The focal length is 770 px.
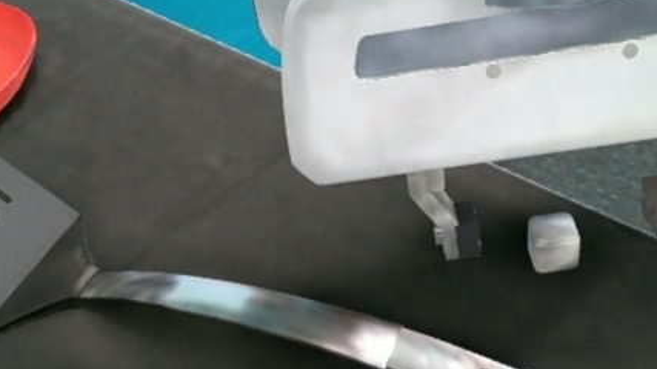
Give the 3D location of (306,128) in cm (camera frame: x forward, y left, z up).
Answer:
(27.2, 0.7, 2.0)

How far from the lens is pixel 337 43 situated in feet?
0.844

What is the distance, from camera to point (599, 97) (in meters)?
0.264

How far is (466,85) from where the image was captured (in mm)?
263

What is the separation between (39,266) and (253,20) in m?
0.735

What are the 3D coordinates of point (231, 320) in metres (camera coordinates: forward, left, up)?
(0.299, 0.038, -0.053)

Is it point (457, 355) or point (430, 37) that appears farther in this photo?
point (457, 355)

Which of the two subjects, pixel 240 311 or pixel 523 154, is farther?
pixel 240 311

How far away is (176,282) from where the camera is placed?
1.056ft

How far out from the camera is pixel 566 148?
0.900 ft

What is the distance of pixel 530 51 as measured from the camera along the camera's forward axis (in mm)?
260

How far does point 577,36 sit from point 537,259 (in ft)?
0.318

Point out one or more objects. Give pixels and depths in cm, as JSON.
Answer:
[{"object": "small white die", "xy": [543, 239], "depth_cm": 30.7}]

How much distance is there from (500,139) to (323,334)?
0.097 meters

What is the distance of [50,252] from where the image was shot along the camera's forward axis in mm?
370

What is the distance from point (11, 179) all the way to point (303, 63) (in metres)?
0.197

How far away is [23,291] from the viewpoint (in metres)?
0.353
